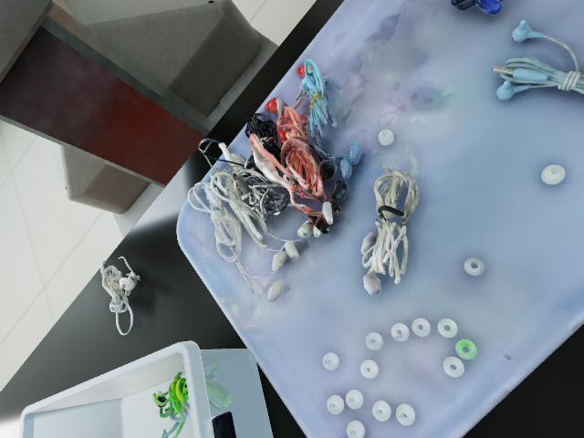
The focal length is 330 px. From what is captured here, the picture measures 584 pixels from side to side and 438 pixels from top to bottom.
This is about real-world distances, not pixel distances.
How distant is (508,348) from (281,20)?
1060 mm

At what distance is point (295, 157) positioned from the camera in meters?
0.252

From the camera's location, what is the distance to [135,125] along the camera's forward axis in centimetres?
43.3

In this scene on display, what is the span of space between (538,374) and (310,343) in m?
0.130

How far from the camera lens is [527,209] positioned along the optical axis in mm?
190

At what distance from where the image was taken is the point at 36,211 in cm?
140.5

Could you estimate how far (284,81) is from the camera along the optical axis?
0.287 meters

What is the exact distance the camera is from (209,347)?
272 millimetres

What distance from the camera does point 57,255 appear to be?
1.239 metres

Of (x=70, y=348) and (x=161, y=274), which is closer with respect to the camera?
(x=161, y=274)

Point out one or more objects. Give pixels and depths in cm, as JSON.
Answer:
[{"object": "knotted white earphones", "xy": [112, 282], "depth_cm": 32.1}, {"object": "light blue earphones", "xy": [542, 71], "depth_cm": 19.3}, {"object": "pink earphones", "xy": [288, 140], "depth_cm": 24.8}]

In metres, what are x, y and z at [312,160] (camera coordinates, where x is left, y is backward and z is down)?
(-0.015, -0.243, -0.044)

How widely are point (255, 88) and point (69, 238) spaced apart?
122.3 centimetres

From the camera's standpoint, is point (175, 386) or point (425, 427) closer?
point (425, 427)

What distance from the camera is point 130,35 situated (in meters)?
0.520

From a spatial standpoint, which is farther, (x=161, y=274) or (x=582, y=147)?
(x=161, y=274)

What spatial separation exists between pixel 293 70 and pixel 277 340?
0.734 feet

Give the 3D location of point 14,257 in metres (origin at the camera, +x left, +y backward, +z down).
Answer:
(1.183, -1.395, 0.165)
